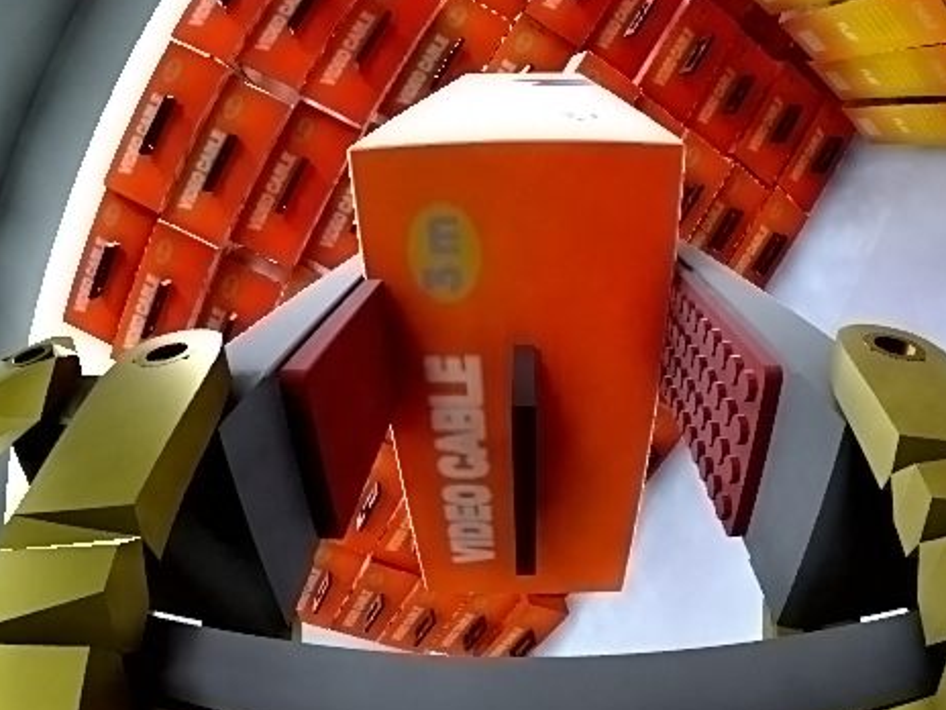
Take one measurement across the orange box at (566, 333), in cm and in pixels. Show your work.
Physical size ≈ 4.2 cm
Edges: (391, 333), (666, 333)
Size in pixels = 666 - 391 = 275 px
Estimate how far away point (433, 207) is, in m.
0.075
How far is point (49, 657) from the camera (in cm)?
1.4
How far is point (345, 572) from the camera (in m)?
0.424
